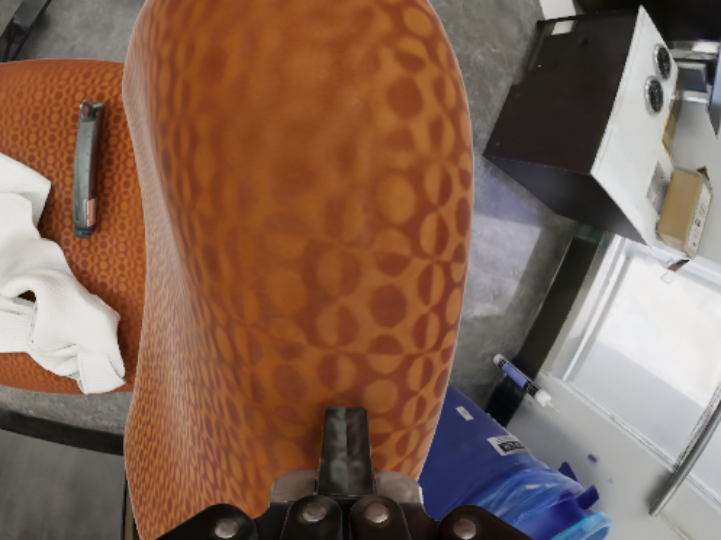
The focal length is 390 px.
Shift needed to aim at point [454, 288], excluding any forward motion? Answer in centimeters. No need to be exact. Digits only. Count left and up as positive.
-4, 4
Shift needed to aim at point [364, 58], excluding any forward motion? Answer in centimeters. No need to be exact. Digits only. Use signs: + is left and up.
-1, 11
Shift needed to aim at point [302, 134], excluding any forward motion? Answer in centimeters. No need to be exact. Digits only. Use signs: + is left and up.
1, 9
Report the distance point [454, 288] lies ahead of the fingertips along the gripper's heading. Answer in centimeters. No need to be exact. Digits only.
2
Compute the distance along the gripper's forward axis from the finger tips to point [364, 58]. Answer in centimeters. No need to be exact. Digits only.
1
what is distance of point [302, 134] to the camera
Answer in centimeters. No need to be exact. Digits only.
9
